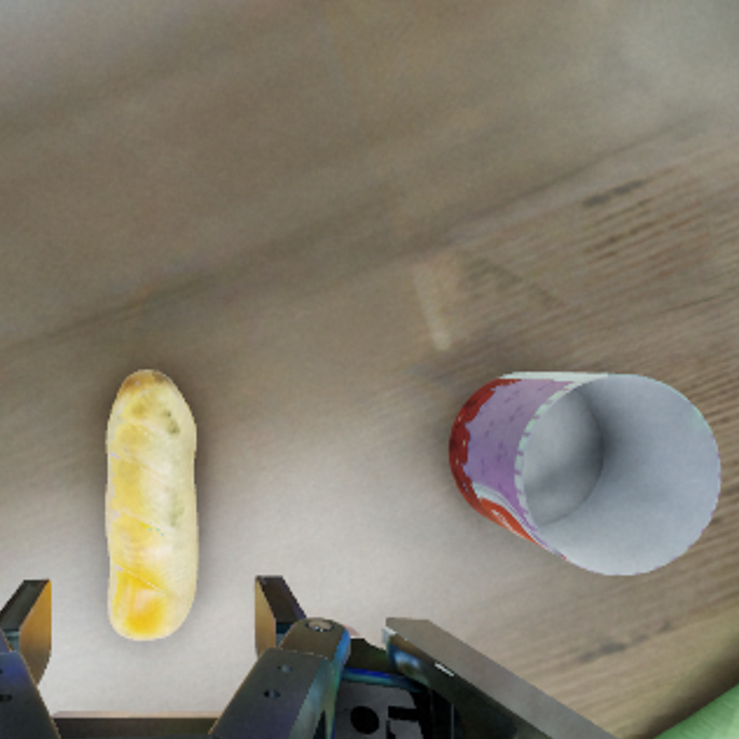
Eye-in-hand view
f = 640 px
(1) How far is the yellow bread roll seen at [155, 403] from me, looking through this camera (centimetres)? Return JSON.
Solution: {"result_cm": 21.8}
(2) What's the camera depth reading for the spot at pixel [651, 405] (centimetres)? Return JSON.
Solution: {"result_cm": 26.0}
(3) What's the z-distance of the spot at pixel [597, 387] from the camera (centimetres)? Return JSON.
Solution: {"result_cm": 27.3}
